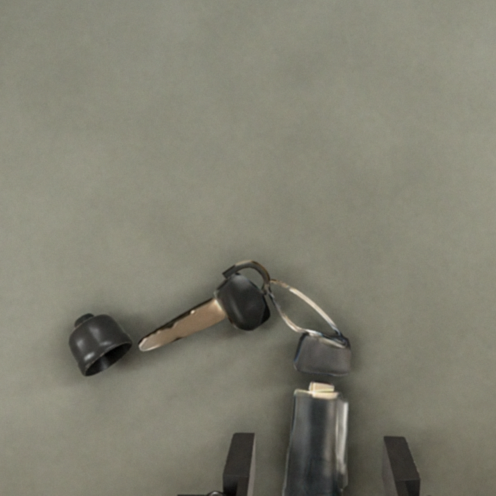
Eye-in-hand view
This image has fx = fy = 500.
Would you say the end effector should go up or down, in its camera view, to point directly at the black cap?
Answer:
up
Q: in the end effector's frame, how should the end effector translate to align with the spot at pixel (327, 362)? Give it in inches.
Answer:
right: 0.1 and up: 1.0
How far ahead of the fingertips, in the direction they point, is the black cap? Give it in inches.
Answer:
0.5
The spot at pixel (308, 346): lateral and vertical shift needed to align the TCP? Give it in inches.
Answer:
left: 0.1 and up: 1.3
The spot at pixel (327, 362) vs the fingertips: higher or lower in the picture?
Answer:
higher
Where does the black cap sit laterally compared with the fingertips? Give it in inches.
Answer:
left: 3.0
